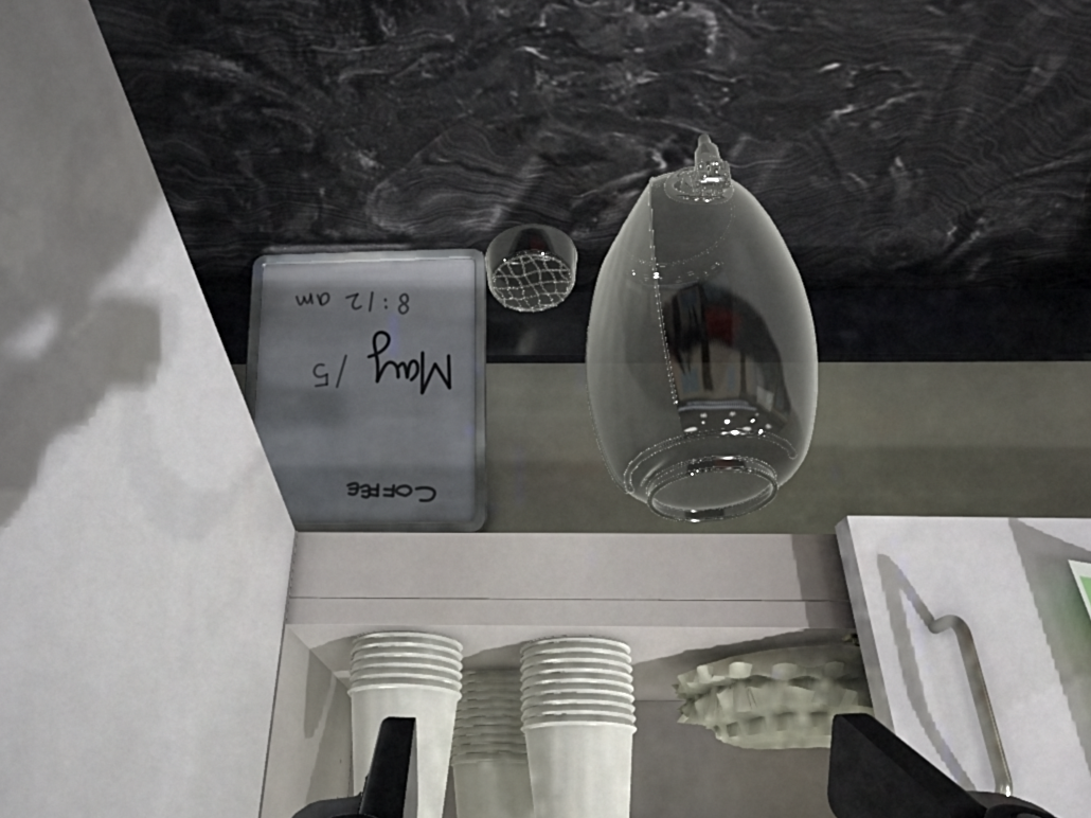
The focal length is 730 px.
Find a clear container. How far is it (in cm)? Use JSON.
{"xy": [737, 416], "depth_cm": 64.1}
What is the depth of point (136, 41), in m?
0.673
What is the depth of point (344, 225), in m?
0.870
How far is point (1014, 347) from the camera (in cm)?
91.4
